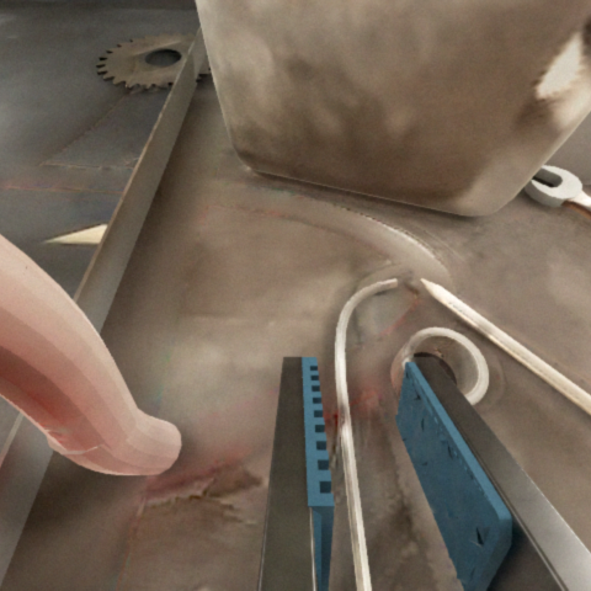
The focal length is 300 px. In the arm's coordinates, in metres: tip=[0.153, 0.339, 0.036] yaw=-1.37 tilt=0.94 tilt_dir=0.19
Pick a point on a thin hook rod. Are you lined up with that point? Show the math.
Thin hook rod: pixel (342, 411)
Going straight down, the gripper lands at: (344, 409)
Gap right in the image ≈ 0.000 m
Gap up in the image ≈ -0.001 m
Image right, in the arm's axes = (cos(yaw), sin(yaw)) = (cos(-1.37), sin(-1.37)) = (0.199, -0.980)
Image up, in the arm's axes = (-sin(yaw), cos(yaw)) = (0.980, 0.199)
Move = gap right × image right + gap up × image up = 0.000 × (0.199, -0.980) + (-0.001) × (0.980, 0.199) = (-0.001, 0.000) m
New position = tip + move = (0.153, 0.339) + (-0.001, 0.000) = (0.152, 0.339) m
Distance to move = √((-0.001)² + 0.000²) = 0.001 m
Lined up (within 0.02 m)? 0.001 < 0.02, so yes
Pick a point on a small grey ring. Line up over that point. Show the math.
Small grey ring: pixel (462, 356)
Going straight down, the gripper lands at: (344, 409)
Gap right in the image ≈ 0.048 m
Gap up in the image ≈ 0.019 m
Image right, in the arm's axes = (cos(yaw), sin(yaw)) = (cos(-1.37), sin(-1.37)) = (0.199, -0.980)
Image up, in the arm's axes = (-sin(yaw), cos(yaw)) = (0.980, 0.199)
Move = gap right × image right + gap up × image up = 0.048 × (0.199, -0.980) + 0.019 × (0.980, 0.199) = (0.028, -0.043) m
New position = tip + move = (0.153, 0.339) + (0.028, -0.043) = (0.181, 0.296) m
Distance to move = √(0.028² + (-0.043)²) = 0.051 m
Lined up to begin with (within 0.02 m)? 0.051 ≥ 0.02, so no
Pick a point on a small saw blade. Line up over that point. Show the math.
Small saw blade: pixel (122, 64)
Going straight down, the gripper lands at: (344, 409)
Gap right in the image ≈ -0.157 m
Gap up in the image ≈ 0.271 m
Image right, in the arm's axes = (cos(yaw), sin(yaw)) = (cos(-1.37), sin(-1.37)) = (0.199, -0.980)
Image up, in the arm's axes = (-sin(yaw), cos(yaw)) = (0.980, 0.199)
Move = gap right × image right + gap up × image up = -0.157 × (0.199, -0.980) + 0.271 × (0.980, 0.199) = (0.234, 0.208) m
New position = tip + move = (0.153, 0.339) + (0.234, 0.208) = (0.387, 0.547) m
Distance to move = √(0.234² + 0.208²) = 0.313 m
Lined up to begin with (within 0.02 m)? 0.313 ≥ 0.02, so no
